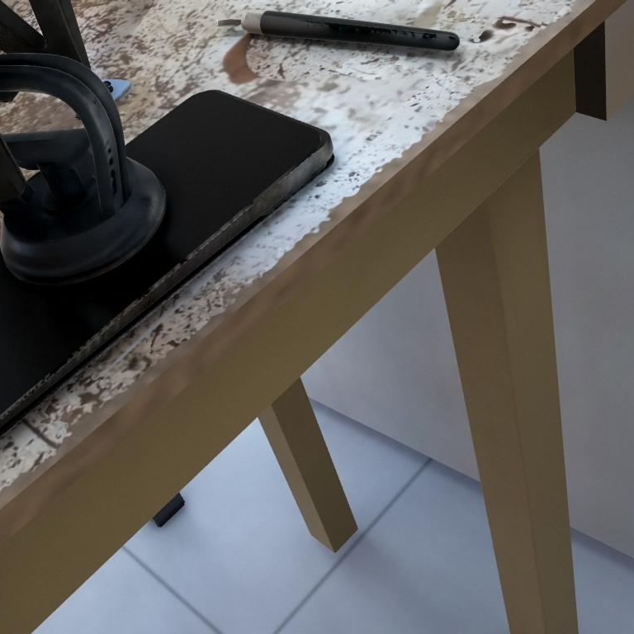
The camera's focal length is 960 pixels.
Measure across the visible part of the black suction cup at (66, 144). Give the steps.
Physical size ≈ 6.7 cm
Edge pixels: (47, 53), (95, 276)
Size in the image = √((95 − 47)² + (276 − 53)²) = 228 px
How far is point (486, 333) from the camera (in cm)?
48.7
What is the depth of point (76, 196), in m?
0.30
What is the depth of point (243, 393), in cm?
32.3
